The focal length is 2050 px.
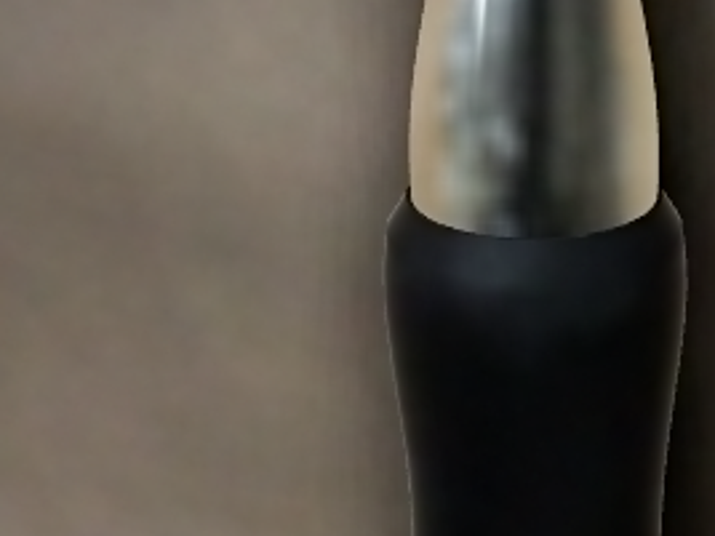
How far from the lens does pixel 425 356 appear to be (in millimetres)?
76

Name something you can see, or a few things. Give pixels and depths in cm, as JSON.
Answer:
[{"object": "black pen", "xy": [556, 468], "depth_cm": 7.6}]

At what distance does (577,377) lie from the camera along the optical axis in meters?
0.074

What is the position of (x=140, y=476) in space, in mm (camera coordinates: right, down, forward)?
(-9, 9, 90)

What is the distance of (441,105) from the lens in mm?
73

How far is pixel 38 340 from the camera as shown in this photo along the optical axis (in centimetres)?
8.8

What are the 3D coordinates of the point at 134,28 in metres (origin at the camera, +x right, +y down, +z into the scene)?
(-0.009, -0.009, 0.083)

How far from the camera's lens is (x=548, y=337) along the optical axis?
73 millimetres

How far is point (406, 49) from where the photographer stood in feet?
0.269

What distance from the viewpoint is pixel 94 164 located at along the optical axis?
8.5cm

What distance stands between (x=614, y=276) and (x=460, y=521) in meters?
0.012

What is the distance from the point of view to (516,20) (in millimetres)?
71
